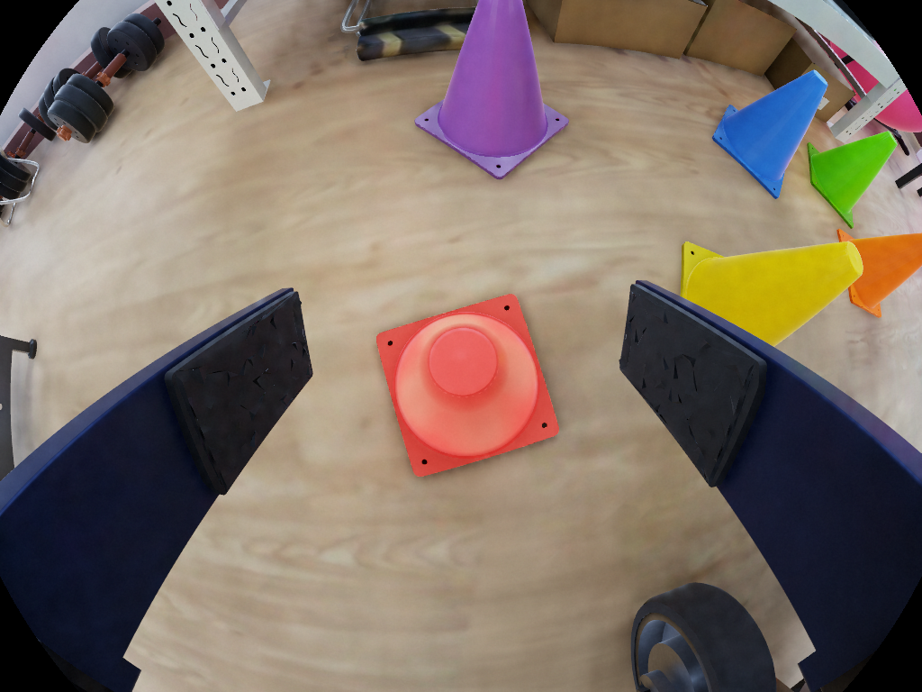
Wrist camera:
Work out how far left or right the purple cone at (505, 110) is from the claw.
3.8 centimetres right

hmm, point (655, 175)... left of my hand or right?
Right

Tell me whether point (652, 468) is left or right of the end effector.
Right

wrist view, how much up or down to line the jaws with the purple cone at (505, 110)?
12.7 centimetres up

What move in the plane normal to the approach direction makes the tool tip face the red cone at (447, 362) head-on?
0.6 centimetres left / 2.3 centimetres down

Compute the x-y correction (end-effector frame, no approach) needed to point the gripper at point (476, 353).
0.4 centimetres right / 2.0 centimetres down

Let me know the depth of the purple cone at (505, 110).
27.9 centimetres

What is the up/down distance the TCP must travel in the tool frame to align with point (652, 468)?
18.2 centimetres down

